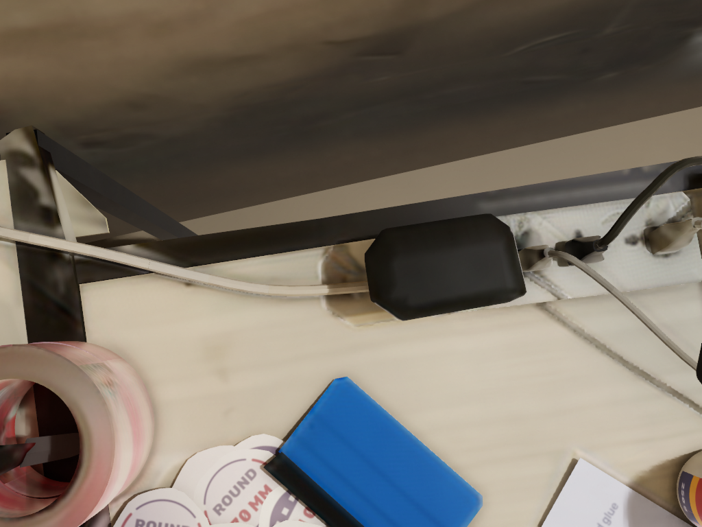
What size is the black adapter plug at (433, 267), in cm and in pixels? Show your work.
Actual size ~ 9.6 cm
Endpoints: (367, 279), (518, 252)
Size in pixels = sqrt((518 - 367)**2 + (279 - 252)**2) = 153 px
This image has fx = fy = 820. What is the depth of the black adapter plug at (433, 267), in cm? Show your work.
Distance = focal length * actual size / size in pixels = 820 * 9.6 / 153 = 51.5 cm
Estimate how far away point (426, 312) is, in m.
0.51
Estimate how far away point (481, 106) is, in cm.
98.5
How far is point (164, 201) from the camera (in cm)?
111.7
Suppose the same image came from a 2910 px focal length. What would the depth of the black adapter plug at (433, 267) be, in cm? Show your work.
Distance = focal length * actual size / size in pixels = 2910 * 9.6 / 153 = 182.6 cm
